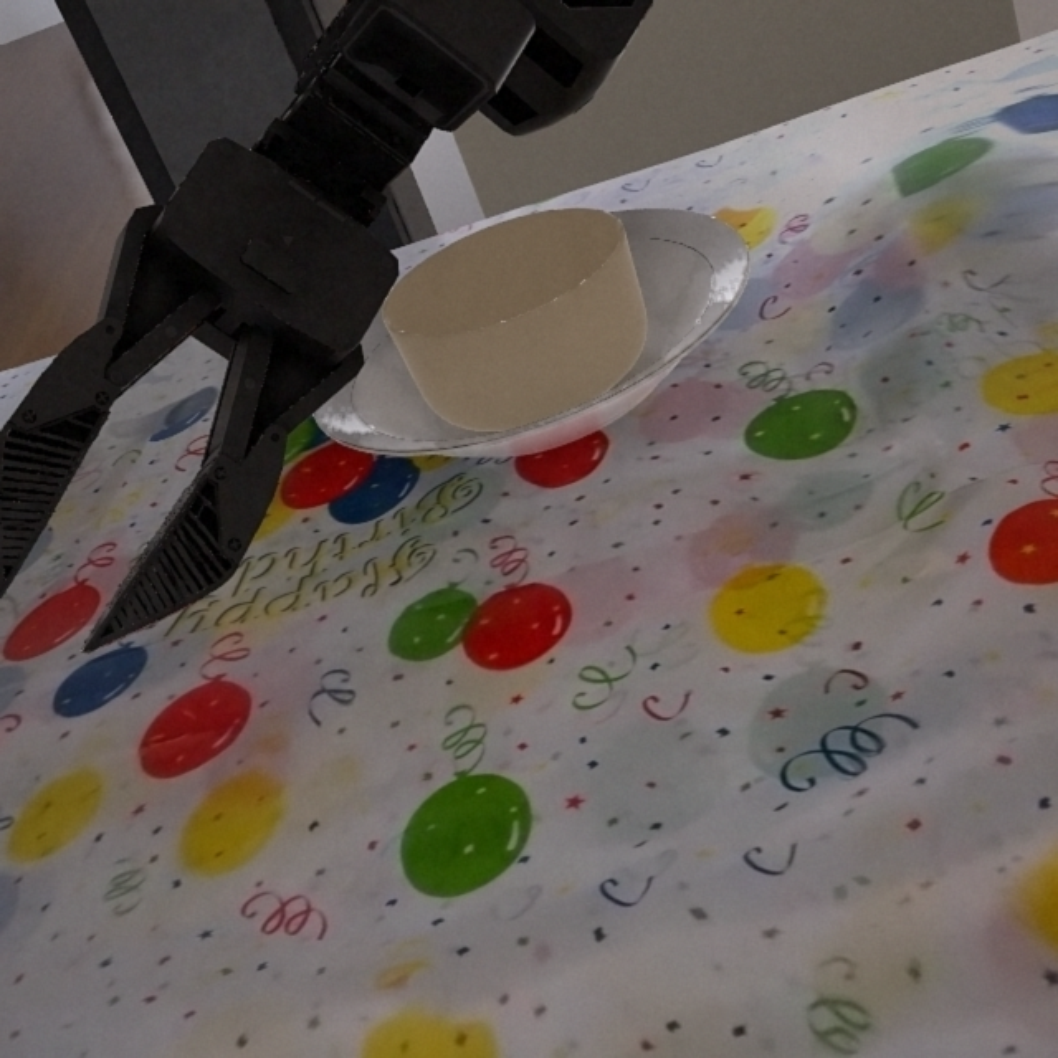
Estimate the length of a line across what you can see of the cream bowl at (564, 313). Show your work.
Actual span ≈ 10.1 cm
Opposite edges: (403, 360), (637, 282)
Apparent span = √((637 − 403)² + (360 − 282)²) = 247 px
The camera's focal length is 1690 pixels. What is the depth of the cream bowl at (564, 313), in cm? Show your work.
Depth = focal length × actual span / apparent span = 1690 × 10.1 / 247 = 69.1 cm
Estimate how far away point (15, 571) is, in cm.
53.7
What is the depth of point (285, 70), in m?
1.03
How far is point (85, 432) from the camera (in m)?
0.56
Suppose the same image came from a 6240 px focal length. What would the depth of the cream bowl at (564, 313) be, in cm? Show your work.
Depth = focal length × actual span / apparent span = 6240 × 10.1 / 247 = 255.2 cm
